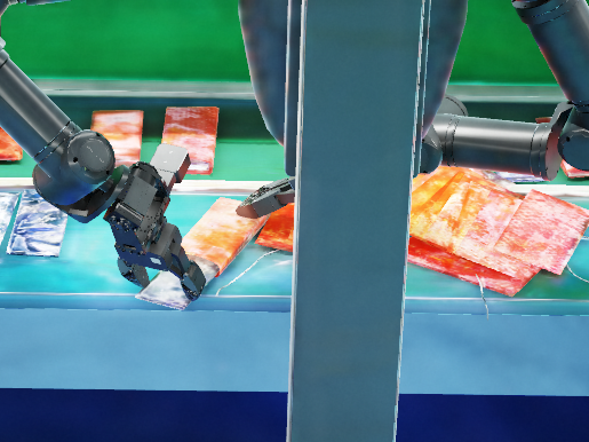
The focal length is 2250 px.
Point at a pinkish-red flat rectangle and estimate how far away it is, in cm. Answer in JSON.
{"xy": [550, 236], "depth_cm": 346.0}
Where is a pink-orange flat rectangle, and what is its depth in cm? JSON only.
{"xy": [472, 250], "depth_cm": 340.0}
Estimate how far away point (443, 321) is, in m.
4.612
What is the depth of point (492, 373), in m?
4.450
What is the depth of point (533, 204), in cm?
352.5
